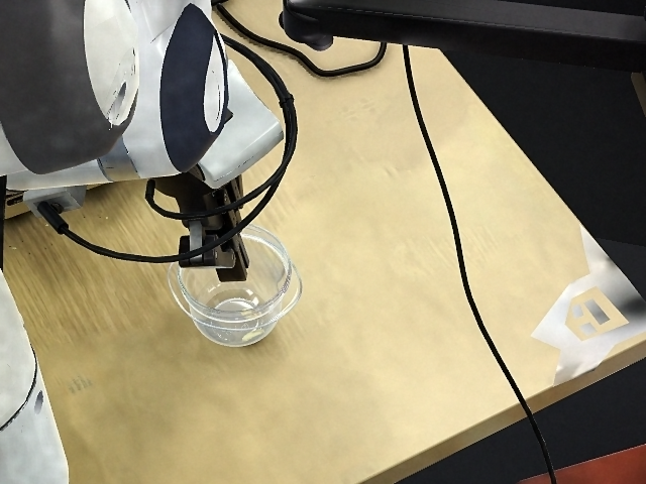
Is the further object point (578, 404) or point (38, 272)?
point (578, 404)

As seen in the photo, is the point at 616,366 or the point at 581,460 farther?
the point at 581,460

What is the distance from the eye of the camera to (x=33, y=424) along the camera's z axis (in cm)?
91.9

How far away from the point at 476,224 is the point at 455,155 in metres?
0.074

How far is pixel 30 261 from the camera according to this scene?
1.672 meters

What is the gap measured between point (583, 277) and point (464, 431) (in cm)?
17.7

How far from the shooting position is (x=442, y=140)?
1750mm

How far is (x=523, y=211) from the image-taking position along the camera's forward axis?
1705mm

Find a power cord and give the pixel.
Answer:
(268, 43)

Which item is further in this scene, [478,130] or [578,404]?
[578,404]

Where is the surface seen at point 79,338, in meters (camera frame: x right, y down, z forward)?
(-0.193, 0.076, 1.627)

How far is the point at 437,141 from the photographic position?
1.749 metres

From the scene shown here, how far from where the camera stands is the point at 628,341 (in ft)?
5.337

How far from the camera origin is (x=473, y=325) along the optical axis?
1636mm

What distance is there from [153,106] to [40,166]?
0.368 m

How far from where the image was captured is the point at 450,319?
163.9cm

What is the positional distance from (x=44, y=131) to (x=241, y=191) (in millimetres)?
680

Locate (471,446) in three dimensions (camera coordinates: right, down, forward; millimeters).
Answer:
(176, 242, 2435)
